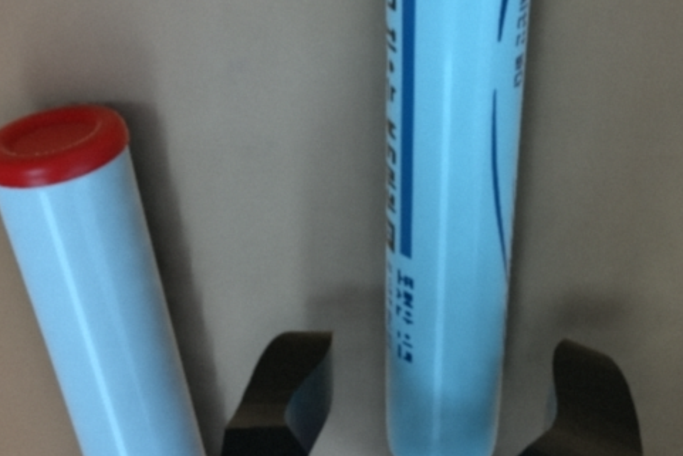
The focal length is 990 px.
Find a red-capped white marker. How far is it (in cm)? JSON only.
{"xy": [87, 225], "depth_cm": 13.0}
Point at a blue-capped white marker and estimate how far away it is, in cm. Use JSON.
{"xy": [449, 36], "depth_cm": 11.3}
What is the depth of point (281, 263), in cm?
15.0
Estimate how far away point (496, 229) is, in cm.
12.6
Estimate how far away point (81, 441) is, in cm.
14.8
